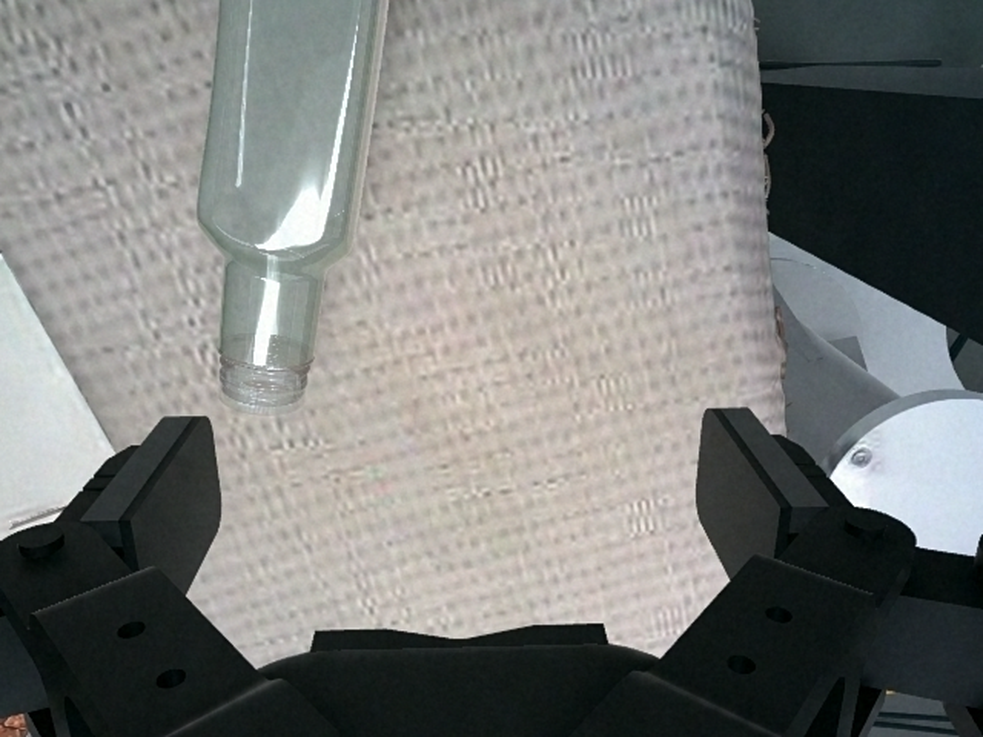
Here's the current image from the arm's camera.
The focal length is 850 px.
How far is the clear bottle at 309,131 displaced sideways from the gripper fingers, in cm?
5.2 left
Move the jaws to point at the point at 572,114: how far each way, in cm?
4.9 right, 4.3 up
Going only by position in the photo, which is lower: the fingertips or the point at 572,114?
the fingertips
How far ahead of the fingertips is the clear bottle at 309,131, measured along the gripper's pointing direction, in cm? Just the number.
17.1
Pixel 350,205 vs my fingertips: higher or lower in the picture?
higher
